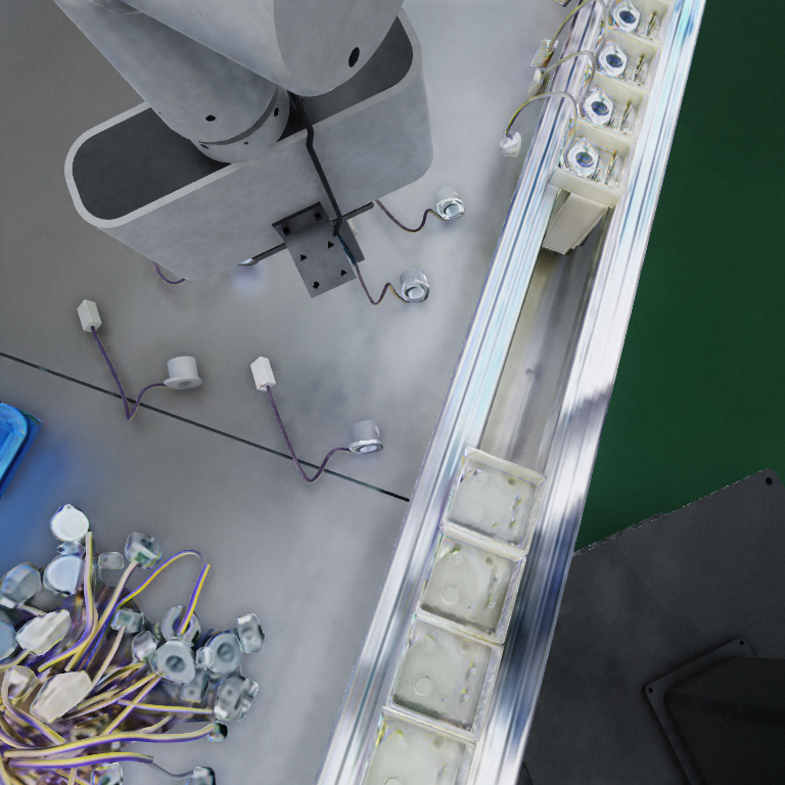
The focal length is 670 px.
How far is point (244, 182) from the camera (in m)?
0.293
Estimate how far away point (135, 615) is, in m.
0.462
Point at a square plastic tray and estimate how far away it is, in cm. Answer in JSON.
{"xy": [474, 602], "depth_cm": 38.8}
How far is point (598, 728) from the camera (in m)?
0.930
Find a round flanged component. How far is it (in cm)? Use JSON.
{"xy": [599, 112], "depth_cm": 50.7}
